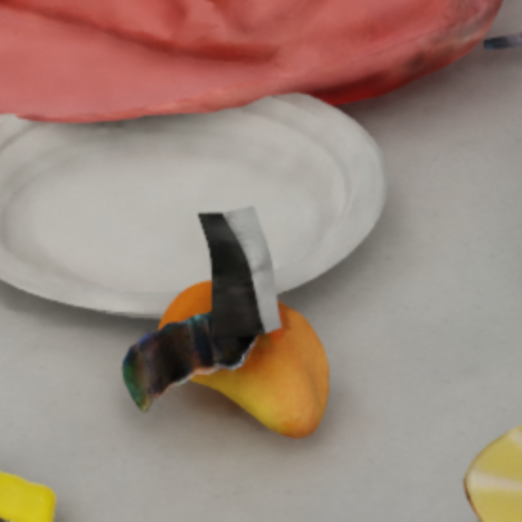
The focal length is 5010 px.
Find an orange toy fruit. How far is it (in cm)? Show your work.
Pixel: (284, 377)
Edges: (223, 393), (253, 208)
Size in pixels = √((253 − 223)² + (393 − 208)²) = 187 px
Actual size ≈ 6.0 cm
Depth = focal length × actual size / size in pixels = 5010 × 6.0 / 187 = 160.7 cm
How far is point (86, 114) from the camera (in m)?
1.74
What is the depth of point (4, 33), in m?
1.77
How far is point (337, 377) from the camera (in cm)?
163.5
